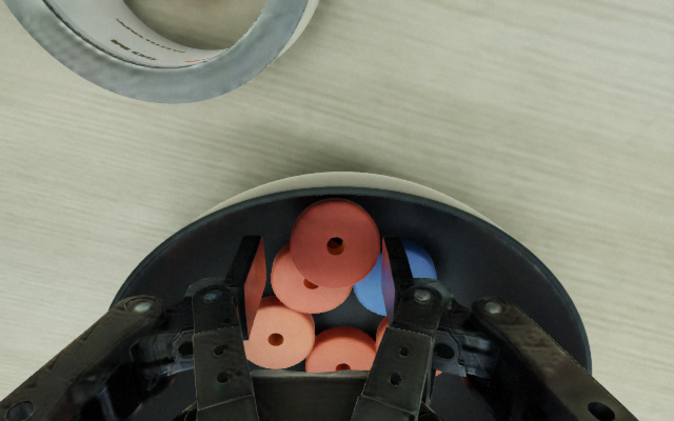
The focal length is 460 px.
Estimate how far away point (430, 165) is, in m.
0.195
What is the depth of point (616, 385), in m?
0.245
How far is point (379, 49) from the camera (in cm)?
17.6
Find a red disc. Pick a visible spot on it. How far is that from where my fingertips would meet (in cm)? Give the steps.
Where the fingertips would meet: pixel (323, 254), depth ≈ 18.2 cm
Red disc: pixel (329, 272), depth ≈ 18.7 cm
Forward = object depth - fingertip depth = 18.7 - 18.2 = 0.5 cm
Right of the fingertips ≈ 0.2 cm
Down from the fingertips ≈ 0.8 cm
Total distance = sqrt(forward^2 + right^2 + down^2) = sqrt(0.5^2 + 0.2^2 + 0.8^2) = 1.0 cm
